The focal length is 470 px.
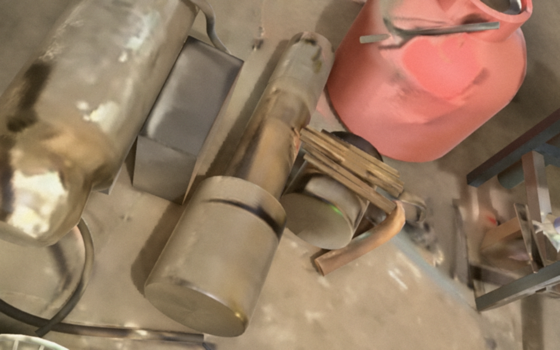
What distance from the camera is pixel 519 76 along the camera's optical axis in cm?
85.3

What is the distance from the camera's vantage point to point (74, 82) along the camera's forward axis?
1.793 ft

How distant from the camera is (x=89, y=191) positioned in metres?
0.577

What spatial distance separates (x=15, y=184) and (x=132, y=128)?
15.9cm

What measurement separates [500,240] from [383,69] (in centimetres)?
40.0

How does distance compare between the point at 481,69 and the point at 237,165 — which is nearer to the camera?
the point at 237,165

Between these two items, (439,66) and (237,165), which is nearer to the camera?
(237,165)

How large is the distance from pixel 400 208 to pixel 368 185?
0.386 feet

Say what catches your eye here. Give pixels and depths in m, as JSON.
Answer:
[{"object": "bent brown rod", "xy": [408, 210], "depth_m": 0.880}, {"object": "dark block", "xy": [169, 155], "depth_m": 0.665}]

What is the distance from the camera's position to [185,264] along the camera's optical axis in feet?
1.934

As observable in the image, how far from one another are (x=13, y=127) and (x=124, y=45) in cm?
16.6

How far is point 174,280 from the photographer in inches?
22.77

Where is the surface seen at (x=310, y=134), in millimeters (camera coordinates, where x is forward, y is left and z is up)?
(775, -50, 67)

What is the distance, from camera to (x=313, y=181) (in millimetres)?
750

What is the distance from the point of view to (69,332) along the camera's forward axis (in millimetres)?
634

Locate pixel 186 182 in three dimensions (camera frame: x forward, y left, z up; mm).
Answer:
(718, 142, -12)

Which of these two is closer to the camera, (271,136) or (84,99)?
(84,99)

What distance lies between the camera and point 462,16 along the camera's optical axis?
30.67 inches
